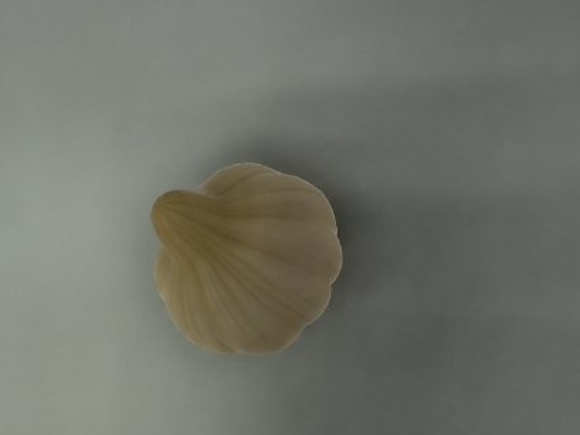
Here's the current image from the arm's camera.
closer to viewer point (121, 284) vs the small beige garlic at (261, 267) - the small beige garlic at (261, 267)
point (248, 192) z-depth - 13.4 cm
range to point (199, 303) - 13.2 cm
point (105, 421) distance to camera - 17.8 cm
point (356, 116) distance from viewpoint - 16.3 cm
